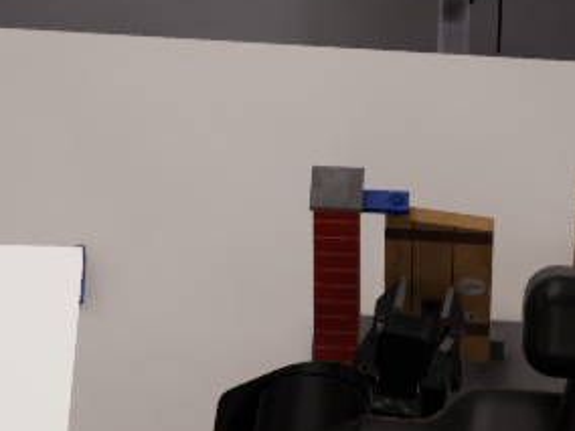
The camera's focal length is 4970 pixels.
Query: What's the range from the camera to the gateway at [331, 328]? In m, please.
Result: Seen from the camera, the gateway at [331, 328] lies at a depth of 4.49 metres.
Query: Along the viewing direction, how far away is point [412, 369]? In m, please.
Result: The distance from the camera to point [412, 369] is 4.25 metres.
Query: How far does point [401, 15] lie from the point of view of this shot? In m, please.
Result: The distance from the camera to point [401, 15] is 5.92 metres.
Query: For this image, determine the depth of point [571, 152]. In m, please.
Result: As far as I can tell, point [571, 152] is 4.73 metres from the camera.
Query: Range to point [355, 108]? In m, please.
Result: Point [355, 108] is at a depth of 4.77 metres.
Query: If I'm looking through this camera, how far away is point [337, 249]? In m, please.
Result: Measured from the camera, point [337, 249] is 4.40 metres away.
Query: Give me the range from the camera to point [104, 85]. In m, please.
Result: From the viewpoint of this photo, point [104, 85] is 4.79 metres away.
